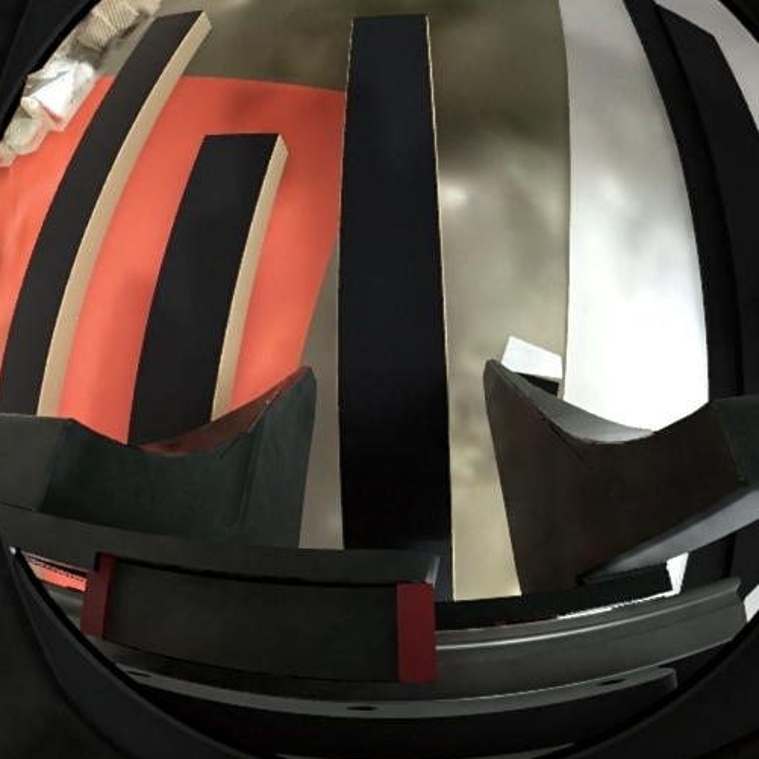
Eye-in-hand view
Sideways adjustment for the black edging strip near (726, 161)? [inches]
Roughly 7 inches right.
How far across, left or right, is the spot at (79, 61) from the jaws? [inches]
Best guess: 8 inches left.
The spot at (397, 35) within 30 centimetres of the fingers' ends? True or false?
true
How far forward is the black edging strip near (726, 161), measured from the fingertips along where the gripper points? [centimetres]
About 9 centimetres along the axis.
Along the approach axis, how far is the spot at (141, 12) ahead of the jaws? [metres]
Approx. 0.24 metres.
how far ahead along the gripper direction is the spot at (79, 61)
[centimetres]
Estimated 19 centimetres.
